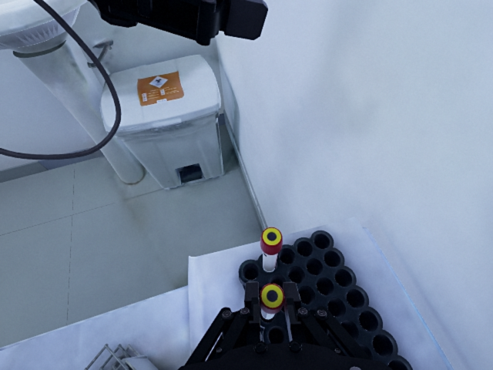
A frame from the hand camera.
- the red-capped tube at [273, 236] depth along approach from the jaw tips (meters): 0.021
